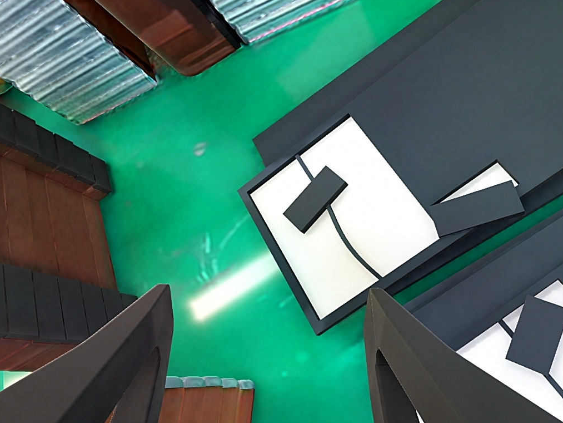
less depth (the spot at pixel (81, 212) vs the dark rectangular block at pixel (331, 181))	the dark rectangular block at pixel (331, 181)
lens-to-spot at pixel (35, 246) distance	273 millimetres
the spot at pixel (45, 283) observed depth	246 millimetres
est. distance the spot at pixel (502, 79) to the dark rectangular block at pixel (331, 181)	94 millimetres
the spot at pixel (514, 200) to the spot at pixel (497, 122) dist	39 millimetres
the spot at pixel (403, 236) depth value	228 millimetres
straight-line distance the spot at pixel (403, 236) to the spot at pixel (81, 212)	218 millimetres
